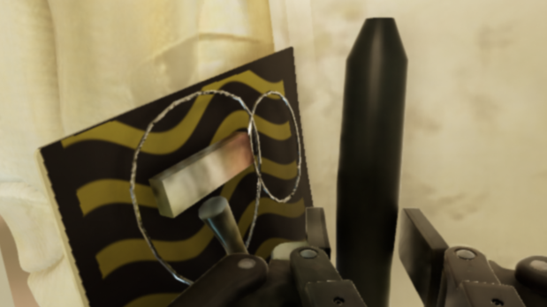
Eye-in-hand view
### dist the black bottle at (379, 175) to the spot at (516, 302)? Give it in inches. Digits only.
2.5

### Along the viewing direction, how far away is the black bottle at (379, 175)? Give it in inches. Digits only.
5.9

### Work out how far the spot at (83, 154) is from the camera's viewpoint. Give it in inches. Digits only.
3.9

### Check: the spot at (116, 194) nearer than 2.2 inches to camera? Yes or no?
No.

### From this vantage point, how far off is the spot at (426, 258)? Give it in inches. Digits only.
5.3

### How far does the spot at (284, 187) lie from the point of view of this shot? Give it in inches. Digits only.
6.7

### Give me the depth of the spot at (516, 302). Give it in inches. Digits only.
3.7

